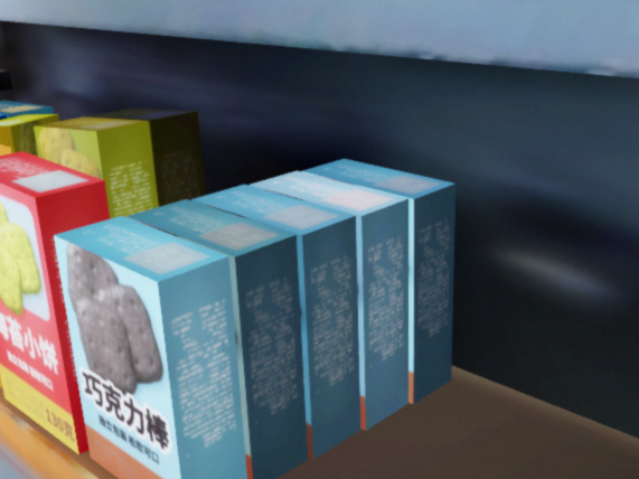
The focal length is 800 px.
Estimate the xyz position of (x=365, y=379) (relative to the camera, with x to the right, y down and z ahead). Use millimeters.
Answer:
(27, 81, 464)

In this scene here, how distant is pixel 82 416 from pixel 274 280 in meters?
0.151

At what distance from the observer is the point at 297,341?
424 mm

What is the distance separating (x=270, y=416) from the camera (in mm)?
422

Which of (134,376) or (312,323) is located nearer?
(134,376)

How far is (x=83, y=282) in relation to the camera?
0.407 metres

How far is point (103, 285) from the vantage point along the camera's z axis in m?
0.392

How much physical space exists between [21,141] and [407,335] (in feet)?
1.073

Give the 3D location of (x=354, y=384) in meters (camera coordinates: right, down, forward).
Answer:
(0.020, 0.084, 0.463)

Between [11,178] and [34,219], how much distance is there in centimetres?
4.0

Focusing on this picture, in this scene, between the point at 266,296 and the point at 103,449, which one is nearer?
the point at 266,296

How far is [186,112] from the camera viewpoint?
0.577m

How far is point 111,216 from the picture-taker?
1.795 feet

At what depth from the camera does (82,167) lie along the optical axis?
0.552 meters

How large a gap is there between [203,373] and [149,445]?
0.053 meters

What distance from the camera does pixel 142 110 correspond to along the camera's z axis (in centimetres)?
61.8
